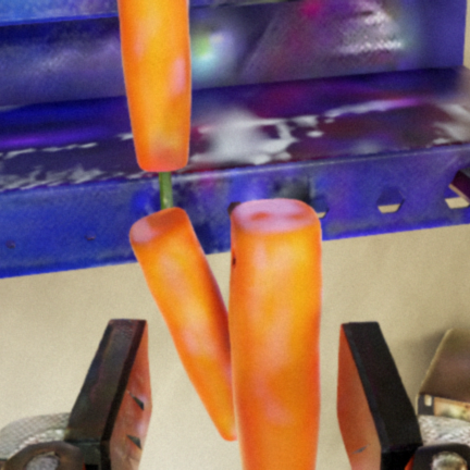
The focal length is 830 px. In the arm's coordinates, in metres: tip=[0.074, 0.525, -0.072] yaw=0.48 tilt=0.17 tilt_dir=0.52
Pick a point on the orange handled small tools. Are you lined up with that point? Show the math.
Orange handled small tools: pixel (196, 324)
Going straight down, the gripper lands at: (242, 346)
Error right in the picture: about -0.008 m
Error up in the picture: about -0.003 m
Picture right, in the arm's axes = (cos(yaw), sin(yaw)) = (cos(0.48), sin(0.48)) = (0.887, 0.462)
Picture up, in the arm's axes = (-sin(yaw), cos(yaw)) = (-0.462, 0.887)
Move = error right * picture right + error up * picture up = -0.008 * (0.887, 0.462) + (-0.003) * (-0.462, 0.887) = (-0.006, -0.006) m
Goal = tip + move = (0.074, 0.525) + (-0.006, -0.006) = (0.068, 0.519) m
Length of the move = sqrt((-0.006)^2 + (-0.006)^2) = 0.008 m
Lined up (within 0.02 m)? 0.008 < 0.02, so yes
